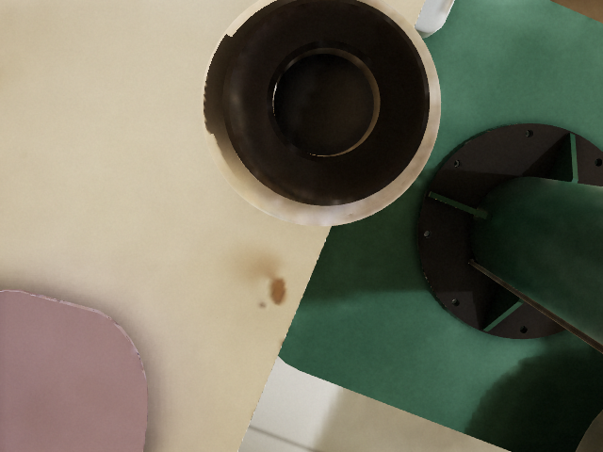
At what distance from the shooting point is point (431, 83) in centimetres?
12.7

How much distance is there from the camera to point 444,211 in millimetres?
809

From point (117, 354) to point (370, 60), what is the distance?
6.37 inches

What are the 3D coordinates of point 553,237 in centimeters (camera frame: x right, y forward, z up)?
(20.6, 57.9, -1.0)

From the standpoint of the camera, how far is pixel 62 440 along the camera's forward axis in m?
0.244

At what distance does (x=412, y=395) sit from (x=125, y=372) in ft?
2.138

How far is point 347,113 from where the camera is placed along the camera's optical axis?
4.85 inches

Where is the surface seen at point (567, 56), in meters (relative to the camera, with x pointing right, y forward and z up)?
(0.301, 0.802, 0.191)

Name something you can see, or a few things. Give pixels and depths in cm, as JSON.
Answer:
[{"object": "thread cone", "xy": [317, 136], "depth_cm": 12.3}]

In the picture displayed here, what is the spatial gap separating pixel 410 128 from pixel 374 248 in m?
0.711

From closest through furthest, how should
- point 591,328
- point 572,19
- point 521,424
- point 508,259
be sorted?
1. point 591,328
2. point 508,259
3. point 572,19
4. point 521,424

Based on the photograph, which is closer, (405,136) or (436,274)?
(405,136)

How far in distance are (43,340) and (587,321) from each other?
1.314 ft

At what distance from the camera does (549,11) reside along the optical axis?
0.795 metres

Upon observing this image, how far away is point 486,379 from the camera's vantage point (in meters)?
0.845

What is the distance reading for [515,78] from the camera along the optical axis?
2.634 feet

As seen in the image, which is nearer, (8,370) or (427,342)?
(8,370)

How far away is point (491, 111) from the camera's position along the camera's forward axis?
0.807 m
